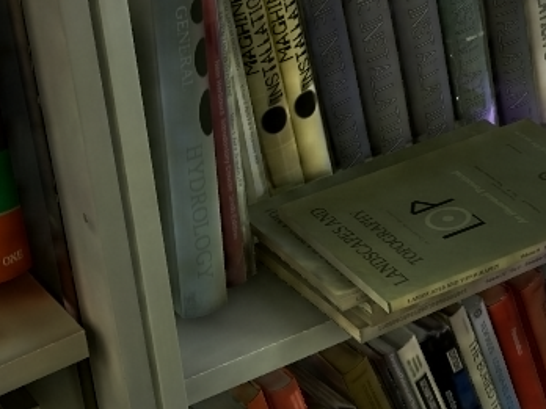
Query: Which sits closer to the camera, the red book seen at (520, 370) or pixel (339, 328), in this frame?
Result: Going with pixel (339, 328).
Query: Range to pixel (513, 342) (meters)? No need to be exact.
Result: 1.7 meters, roughly.
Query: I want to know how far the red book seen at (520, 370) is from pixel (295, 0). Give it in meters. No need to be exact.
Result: Approximately 0.5 meters.
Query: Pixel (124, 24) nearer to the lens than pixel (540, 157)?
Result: yes
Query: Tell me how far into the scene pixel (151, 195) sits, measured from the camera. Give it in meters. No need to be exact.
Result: Its depth is about 1.2 meters.
